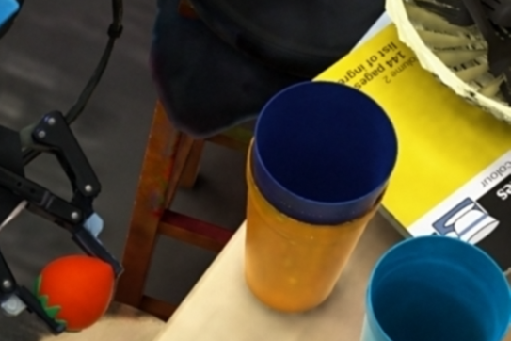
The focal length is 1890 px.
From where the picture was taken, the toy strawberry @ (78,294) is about 1.14 m away.
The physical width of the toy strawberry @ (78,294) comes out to 0.05 m.
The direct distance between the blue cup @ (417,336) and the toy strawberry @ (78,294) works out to 0.25 m.
